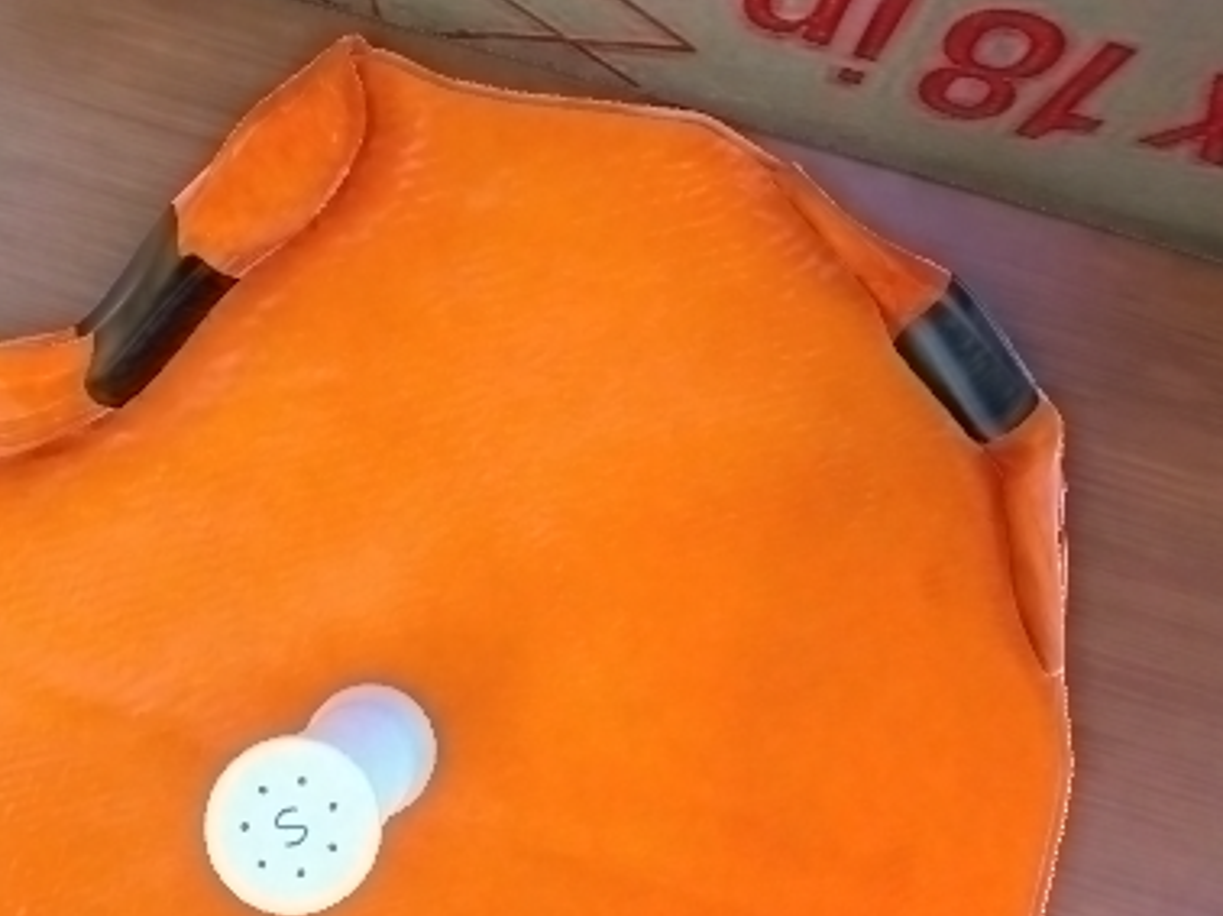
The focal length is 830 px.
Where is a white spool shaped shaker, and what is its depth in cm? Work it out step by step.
Location: (260, 836)
Edges: (268, 741), (378, 850)
Size in the image = √((378 − 268)² + (850 − 741)²) = 155 px
True size ≈ 2.6 cm
Depth = focal length × true size ÷ size in the image = 830 × 2.6 ÷ 155 = 13.9 cm
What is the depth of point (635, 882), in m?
0.185
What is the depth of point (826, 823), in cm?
18.5
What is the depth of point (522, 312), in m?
0.190
